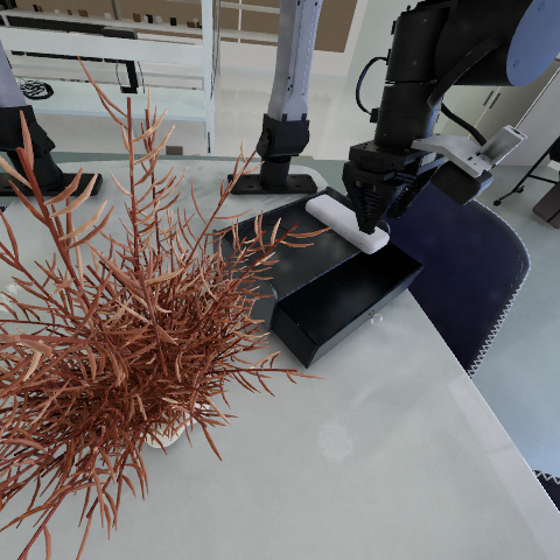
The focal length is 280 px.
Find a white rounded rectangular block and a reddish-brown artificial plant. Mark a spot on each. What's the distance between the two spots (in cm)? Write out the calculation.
White rounded rectangular block: at (343, 222), depth ≈ 41.5 cm
Reddish-brown artificial plant: at (156, 354), depth ≈ 18.7 cm
Difference in the image plane ≈ 24.3 cm
Depth difference = 41.5 - 18.7 = 22.8 cm
Total distance = √(difference in the image plane² + depth difference²) = √(24.3² + 22.8²) = 33.3 cm
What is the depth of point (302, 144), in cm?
52.3
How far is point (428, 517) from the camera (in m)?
0.262
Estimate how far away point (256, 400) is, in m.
0.318
